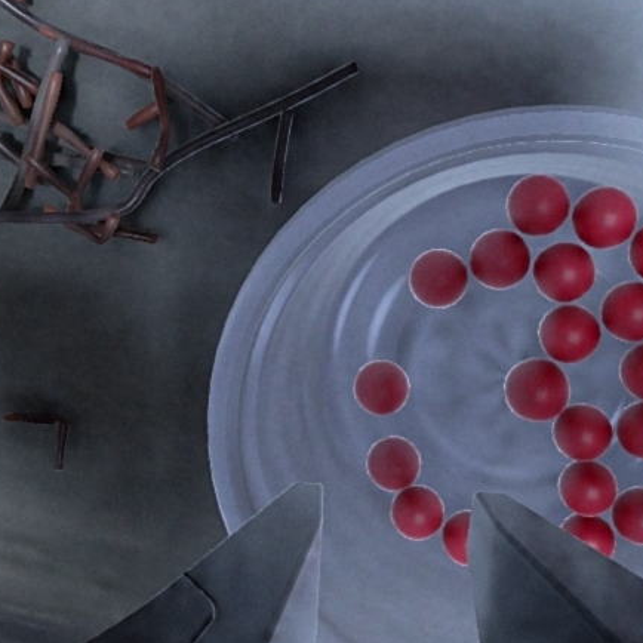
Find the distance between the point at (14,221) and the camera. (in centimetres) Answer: 17.2cm
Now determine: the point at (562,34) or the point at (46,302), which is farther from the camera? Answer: the point at (46,302)
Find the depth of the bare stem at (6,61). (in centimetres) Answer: 17.1cm
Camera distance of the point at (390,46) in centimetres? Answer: 16.6cm
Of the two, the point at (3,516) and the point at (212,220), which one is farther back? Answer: the point at (3,516)
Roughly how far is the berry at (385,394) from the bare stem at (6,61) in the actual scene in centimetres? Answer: 11.2cm
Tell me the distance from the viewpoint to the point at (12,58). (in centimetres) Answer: 17.5cm
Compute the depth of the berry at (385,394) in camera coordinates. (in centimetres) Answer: 17.1cm
